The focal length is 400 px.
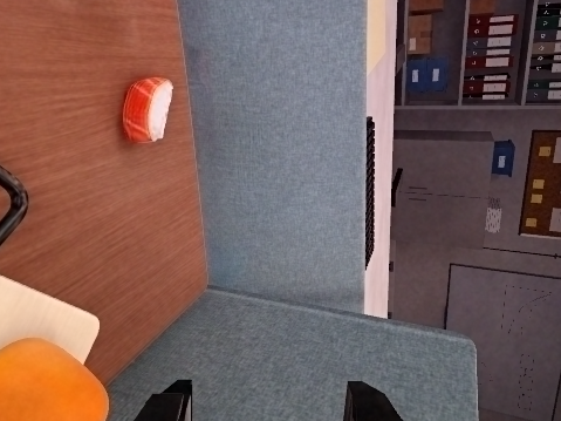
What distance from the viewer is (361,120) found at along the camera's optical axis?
48.1 centimetres

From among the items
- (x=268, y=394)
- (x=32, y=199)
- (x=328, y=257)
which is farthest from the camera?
(x=328, y=257)

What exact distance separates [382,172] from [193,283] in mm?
884

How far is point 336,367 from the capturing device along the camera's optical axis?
1.195 feet

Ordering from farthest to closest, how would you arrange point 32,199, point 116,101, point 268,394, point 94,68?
point 268,394 → point 116,101 → point 94,68 → point 32,199

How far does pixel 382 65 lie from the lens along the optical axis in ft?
3.473

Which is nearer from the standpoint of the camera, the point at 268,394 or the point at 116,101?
the point at 116,101

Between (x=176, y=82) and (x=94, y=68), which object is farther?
(x=176, y=82)

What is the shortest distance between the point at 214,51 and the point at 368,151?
1.670ft

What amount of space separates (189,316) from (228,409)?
0.141 m

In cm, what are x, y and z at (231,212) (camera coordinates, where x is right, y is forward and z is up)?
(-6.4, 52.9, -0.2)

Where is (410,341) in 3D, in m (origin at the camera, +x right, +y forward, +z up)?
(0.125, 0.390, -0.125)

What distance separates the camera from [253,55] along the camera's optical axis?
0.454 meters

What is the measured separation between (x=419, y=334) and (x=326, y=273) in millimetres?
177

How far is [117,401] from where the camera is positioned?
34.4cm

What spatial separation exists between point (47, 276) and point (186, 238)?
15.6 cm

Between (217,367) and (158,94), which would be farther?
(217,367)

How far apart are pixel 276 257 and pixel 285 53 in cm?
26.3

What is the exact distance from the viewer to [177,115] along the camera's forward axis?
38.8cm

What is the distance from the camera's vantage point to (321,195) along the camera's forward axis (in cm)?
51.5

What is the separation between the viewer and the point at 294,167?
50.2cm

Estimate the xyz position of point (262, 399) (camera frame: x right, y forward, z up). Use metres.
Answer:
(-0.014, 0.337, -0.153)

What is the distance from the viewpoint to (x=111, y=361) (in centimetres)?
34.5
